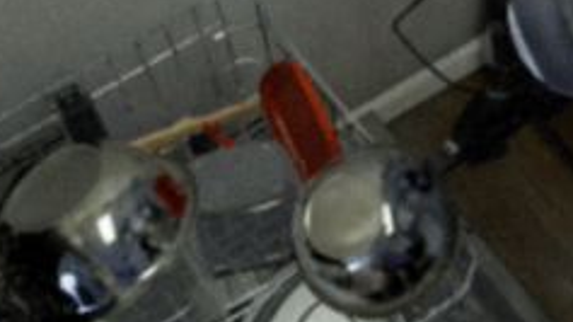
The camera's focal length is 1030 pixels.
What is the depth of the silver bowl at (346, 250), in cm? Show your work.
Actual size ~ 19.3 cm
Edges: (312, 293), (431, 174)
Size in the image = sqrt((431 - 312)**2 + (293 - 174)**2) = 168 px
Distance = focal length * actual size / size in the image = 1030 * 19.3 / 168 = 118.3 cm
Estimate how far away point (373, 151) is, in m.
1.122
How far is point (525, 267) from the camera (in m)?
1.848
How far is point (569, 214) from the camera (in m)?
1.883
